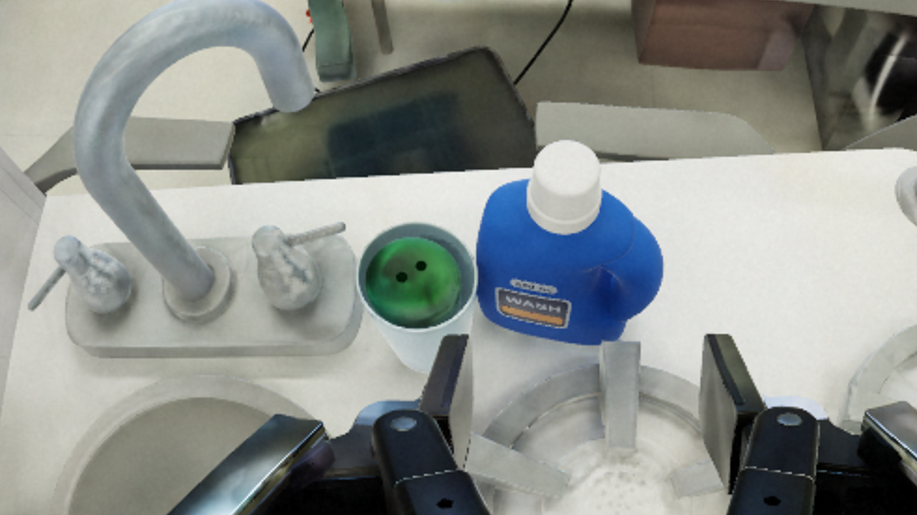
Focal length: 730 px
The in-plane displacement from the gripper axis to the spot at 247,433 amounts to 160 mm left and 116 mm down.
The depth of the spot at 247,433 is 329 mm.
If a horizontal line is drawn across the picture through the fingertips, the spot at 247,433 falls below it.
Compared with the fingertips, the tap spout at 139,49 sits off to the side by 141 mm left.
